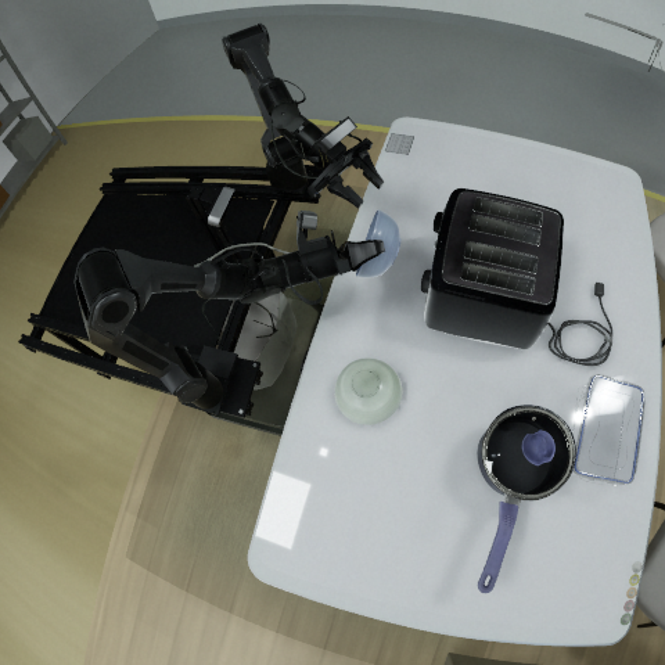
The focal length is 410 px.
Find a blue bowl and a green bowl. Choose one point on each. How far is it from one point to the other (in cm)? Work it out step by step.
Blue bowl: pixel (383, 220), depth: about 69.8 cm
Green bowl: pixel (371, 395), depth: about 72.8 cm
Gap in the image plane: about 30.5 cm
Depth gap = 72.8 - 69.8 = 3.0 cm
Straight-line distance = sqrt(gap in the image plane^2 + depth gap^2) = sqrt(30.5^2 + 3.0^2) = 30.6 cm
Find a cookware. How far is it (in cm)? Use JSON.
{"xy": [535, 446], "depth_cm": 61.8}
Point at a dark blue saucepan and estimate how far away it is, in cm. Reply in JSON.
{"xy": [510, 502], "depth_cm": 62.6}
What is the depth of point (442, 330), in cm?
81.3
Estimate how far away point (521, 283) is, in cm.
71.4
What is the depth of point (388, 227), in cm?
69.9
